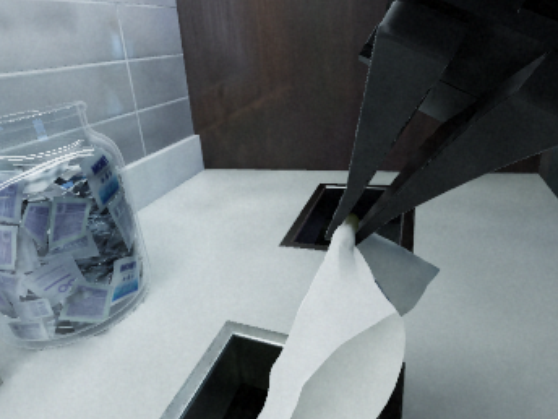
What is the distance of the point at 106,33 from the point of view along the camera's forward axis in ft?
2.12

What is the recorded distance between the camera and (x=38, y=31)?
0.51 m

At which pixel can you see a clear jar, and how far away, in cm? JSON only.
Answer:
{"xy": [59, 250], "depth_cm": 33.7}

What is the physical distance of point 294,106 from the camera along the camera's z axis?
85.9 cm

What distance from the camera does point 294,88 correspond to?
843 mm

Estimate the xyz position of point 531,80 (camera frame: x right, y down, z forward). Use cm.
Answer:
(5.9, -3.1, 10.0)

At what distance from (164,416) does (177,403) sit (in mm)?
16

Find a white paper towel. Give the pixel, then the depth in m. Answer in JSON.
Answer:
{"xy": [344, 309], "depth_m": 0.158}

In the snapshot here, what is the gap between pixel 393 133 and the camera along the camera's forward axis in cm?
14.1

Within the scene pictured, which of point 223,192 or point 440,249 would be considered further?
point 223,192

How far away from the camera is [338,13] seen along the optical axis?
2.495 feet

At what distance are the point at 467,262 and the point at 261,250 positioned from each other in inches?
10.71

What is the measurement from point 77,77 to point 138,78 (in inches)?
6.60

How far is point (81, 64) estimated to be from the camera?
0.60m

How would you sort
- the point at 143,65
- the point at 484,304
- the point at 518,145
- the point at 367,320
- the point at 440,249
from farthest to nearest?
1. the point at 143,65
2. the point at 440,249
3. the point at 484,304
4. the point at 367,320
5. the point at 518,145

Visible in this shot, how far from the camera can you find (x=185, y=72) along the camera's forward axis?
90.6 cm

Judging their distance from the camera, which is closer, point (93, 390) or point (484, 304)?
point (93, 390)

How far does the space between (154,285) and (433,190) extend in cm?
42.9

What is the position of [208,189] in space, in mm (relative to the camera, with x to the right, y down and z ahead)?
(-183, -46, 849)
